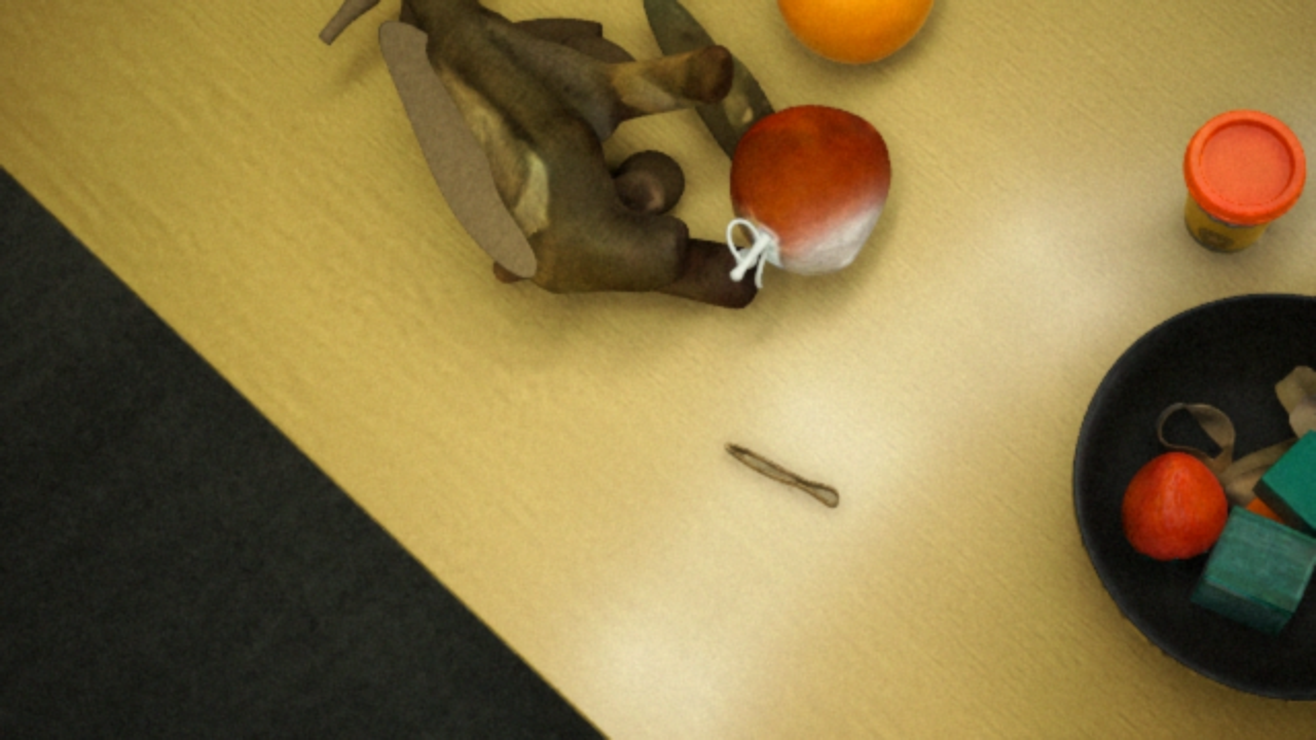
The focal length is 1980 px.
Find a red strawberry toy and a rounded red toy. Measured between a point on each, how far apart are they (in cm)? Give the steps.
Red strawberry toy: pixel (1156, 521), depth ≈ 81.9 cm
Rounded red toy: pixel (782, 179), depth ≈ 85.1 cm
Gap across the image ≈ 21.0 cm
Depth gap = 85.1 − 81.9 = 3.2 cm
Distance = √(gap across the image² + depth gap²) = √(21.0² + 3.2²) = 21.2 cm
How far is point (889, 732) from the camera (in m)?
0.843
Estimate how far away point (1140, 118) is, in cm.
92.7
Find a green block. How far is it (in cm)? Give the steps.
Position in the image: (1243, 582)
Edge pixels: (1236, 620), (1278, 523)
Apparent span = √((1278 − 1236)² + (620 − 523)²) = 106 px
Actual span ≈ 4.6 cm
Depth = focal length × actual span ÷ apparent span = 1980 × 4.6 ÷ 106 = 85.9 cm
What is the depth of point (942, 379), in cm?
89.3
